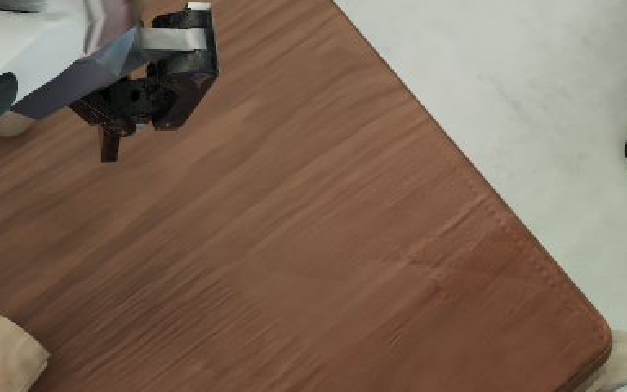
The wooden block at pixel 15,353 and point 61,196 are 9.4 centimetres apart.
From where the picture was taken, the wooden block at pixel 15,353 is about 54.0 centimetres away.
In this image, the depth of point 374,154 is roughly 64.6 centimetres.
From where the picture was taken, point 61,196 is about 60.1 centimetres away.
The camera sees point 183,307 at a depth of 59.6 centimetres.
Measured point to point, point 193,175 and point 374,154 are 9.8 centimetres apart.
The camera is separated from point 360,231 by 63.0 centimetres.
